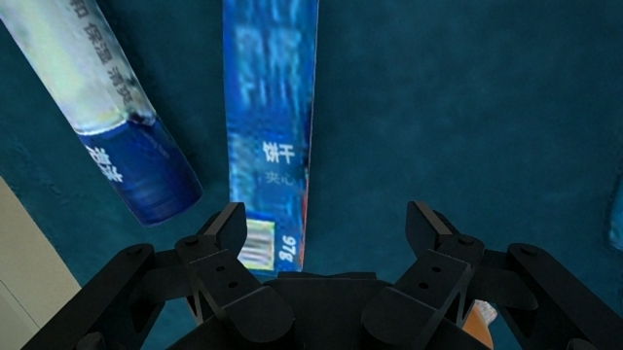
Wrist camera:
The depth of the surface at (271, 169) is 182 millimetres.
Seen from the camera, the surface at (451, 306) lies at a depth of 84 millimetres.
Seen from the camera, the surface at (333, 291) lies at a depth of 80 millimetres.
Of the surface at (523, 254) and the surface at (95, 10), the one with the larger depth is the surface at (95, 10).
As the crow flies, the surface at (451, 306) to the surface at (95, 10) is 244 millimetres.
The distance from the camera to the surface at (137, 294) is 100 millimetres.
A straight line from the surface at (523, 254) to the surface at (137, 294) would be 133 millimetres long.
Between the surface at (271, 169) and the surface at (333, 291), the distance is 113 millimetres.
